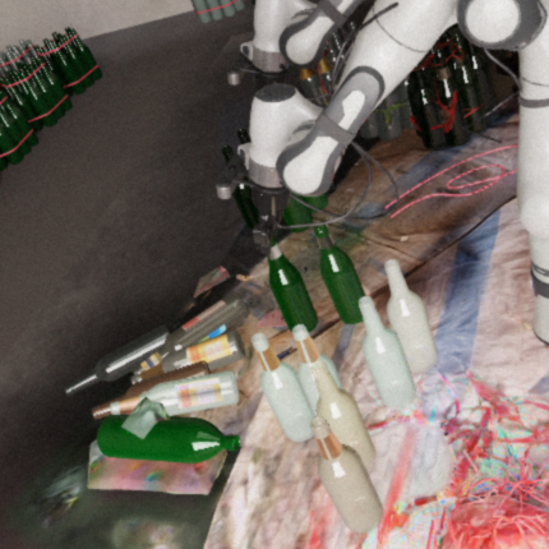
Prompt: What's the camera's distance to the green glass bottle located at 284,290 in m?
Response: 1.51

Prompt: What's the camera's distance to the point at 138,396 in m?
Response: 1.49

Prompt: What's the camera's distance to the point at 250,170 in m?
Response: 1.34

